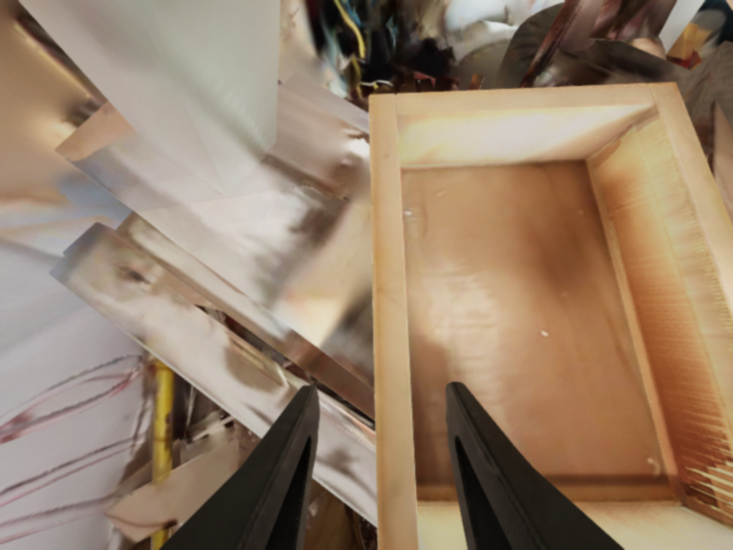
Looking at pixel (654, 302) and pixel (266, 51), the camera sits closer to pixel (266, 51).
The estimated depth of pixel (706, 251) from the camera is 0.111 meters.
The camera's distance to pixel (157, 61) comes out to 0.067 meters.
Pixel (509, 455) has a depth from the camera of 0.062 meters.
Relative to the camera, pixel (218, 117) sits at a depth of 0.102 meters.
Measured from the camera, pixel (100, 78) is 0.105 meters away.
